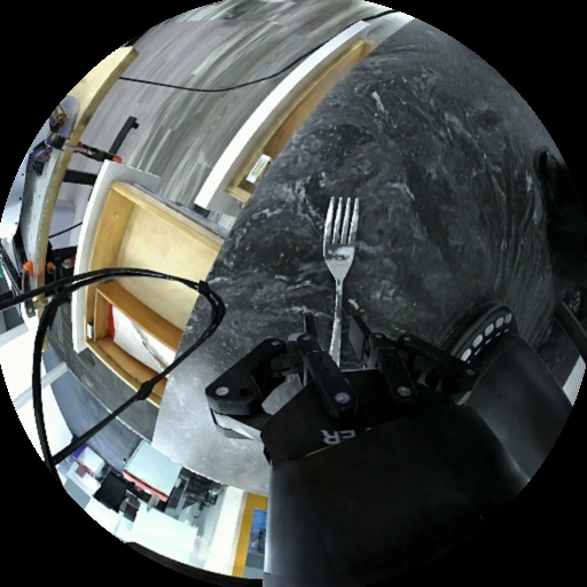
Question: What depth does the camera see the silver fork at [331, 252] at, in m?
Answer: Estimated at 0.172 m.

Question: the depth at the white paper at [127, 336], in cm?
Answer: It's roughly 36.5 cm from the lens.

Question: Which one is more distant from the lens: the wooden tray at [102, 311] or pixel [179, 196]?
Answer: Pixel [179, 196] is further.

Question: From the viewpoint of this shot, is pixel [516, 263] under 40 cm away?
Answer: Yes

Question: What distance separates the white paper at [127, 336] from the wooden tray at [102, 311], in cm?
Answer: Close to 8.5 cm.

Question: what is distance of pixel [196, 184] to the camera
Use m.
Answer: Its depth is about 0.936 m.

